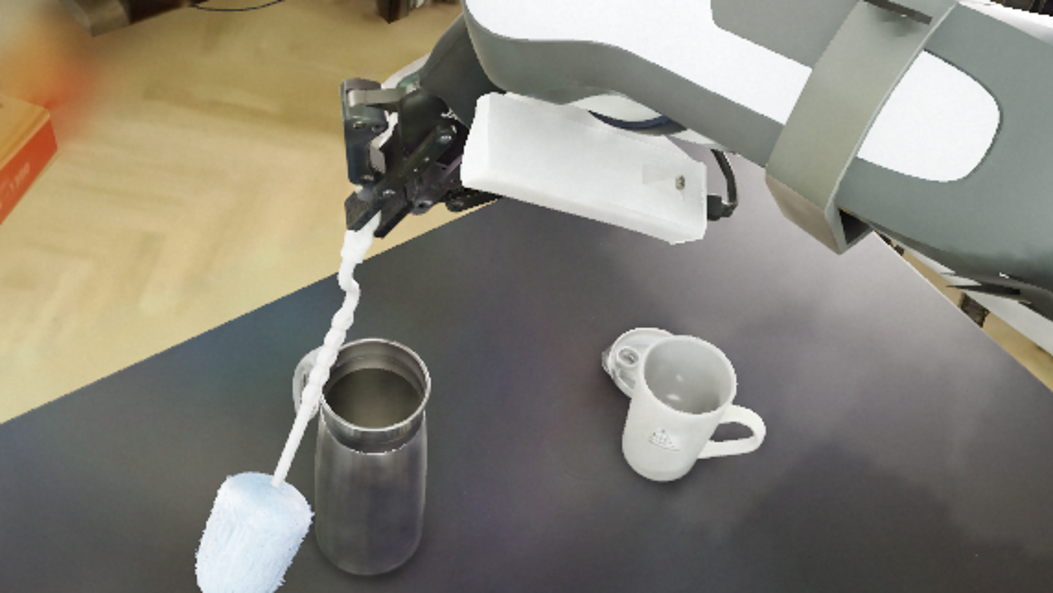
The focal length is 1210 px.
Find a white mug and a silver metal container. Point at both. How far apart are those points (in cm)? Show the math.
White mug: at (682, 424), depth ~ 103.3 cm
Silver metal container: at (380, 435), depth ~ 88.1 cm
Offset across the image ~ 25.1 cm
Depth offset = 103.3 - 88.1 = 15.2 cm
Straight-line distance = sqrt(offset across the image**2 + depth offset**2) = sqrt(25.1**2 + 15.2**2) = 29.3 cm
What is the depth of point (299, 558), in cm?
105.4
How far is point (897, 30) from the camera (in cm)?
30.7
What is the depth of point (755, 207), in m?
1.35
